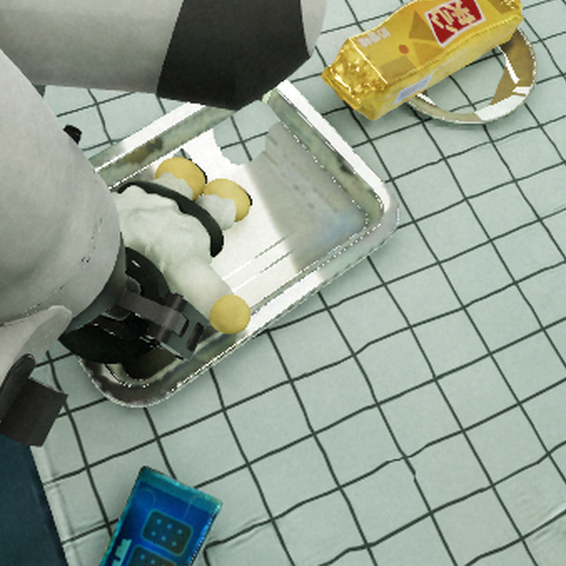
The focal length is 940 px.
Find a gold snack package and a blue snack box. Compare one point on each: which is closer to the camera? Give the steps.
Gold snack package: pixel (473, 20), depth ≈ 73.4 cm
Blue snack box: pixel (166, 508), depth ≈ 52.8 cm
Depths: 52.8 < 73.4
Answer: blue snack box
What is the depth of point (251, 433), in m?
0.601
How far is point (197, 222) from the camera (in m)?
0.611
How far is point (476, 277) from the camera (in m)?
0.672
